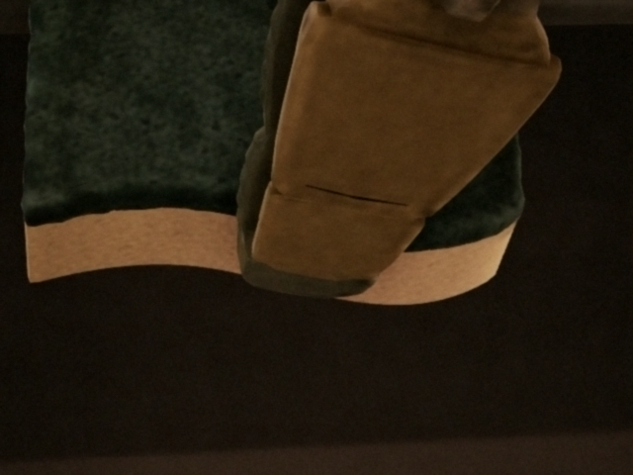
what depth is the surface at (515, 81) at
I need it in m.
0.311m
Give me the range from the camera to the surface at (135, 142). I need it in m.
0.372m
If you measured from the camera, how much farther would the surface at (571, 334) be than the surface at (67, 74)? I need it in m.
0.303m
